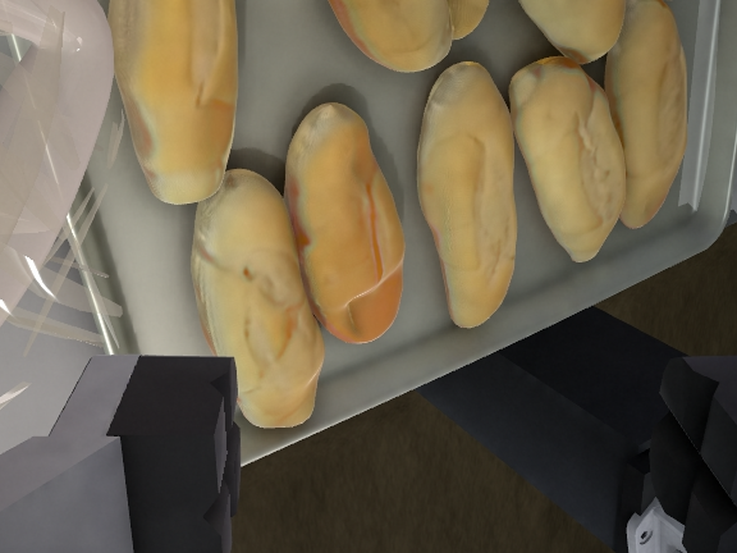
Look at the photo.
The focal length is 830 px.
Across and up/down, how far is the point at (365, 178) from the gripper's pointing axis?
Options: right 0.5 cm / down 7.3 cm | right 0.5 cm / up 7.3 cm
right 0.5 cm / down 7.3 cm

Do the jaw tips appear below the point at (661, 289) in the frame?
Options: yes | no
yes

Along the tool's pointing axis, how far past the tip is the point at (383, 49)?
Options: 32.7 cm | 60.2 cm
32.7 cm

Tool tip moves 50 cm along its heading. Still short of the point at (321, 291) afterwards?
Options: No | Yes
No

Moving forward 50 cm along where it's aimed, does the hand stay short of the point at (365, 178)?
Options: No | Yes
No

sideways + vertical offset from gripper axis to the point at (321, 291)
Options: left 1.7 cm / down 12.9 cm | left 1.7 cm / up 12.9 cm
left 1.7 cm / down 12.9 cm

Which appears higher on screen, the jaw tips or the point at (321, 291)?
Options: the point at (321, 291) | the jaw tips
the point at (321, 291)

